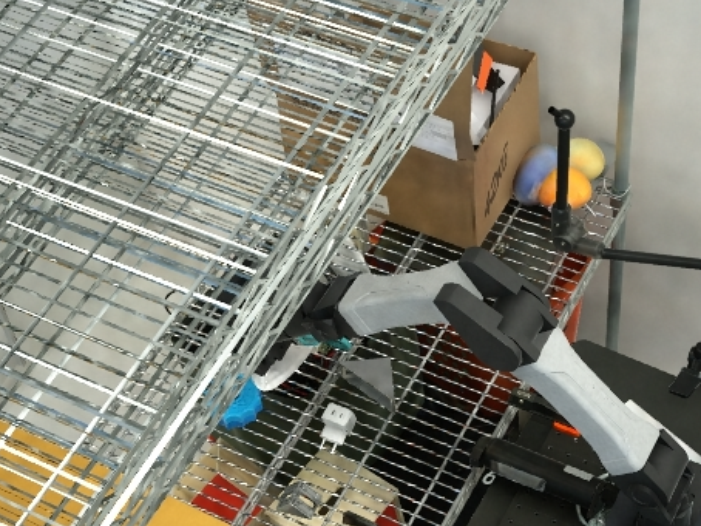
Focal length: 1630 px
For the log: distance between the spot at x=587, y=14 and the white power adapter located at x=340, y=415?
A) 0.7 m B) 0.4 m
A
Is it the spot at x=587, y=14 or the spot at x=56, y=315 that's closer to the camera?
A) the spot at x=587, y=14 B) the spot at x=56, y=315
A
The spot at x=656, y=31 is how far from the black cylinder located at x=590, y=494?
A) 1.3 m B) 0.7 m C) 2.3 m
B
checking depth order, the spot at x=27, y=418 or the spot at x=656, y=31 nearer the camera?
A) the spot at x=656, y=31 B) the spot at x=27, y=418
A
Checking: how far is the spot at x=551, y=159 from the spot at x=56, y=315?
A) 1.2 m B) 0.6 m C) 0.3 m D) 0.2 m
A
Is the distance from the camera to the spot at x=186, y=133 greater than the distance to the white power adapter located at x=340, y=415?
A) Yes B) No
B
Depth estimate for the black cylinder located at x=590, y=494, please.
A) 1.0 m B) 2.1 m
B
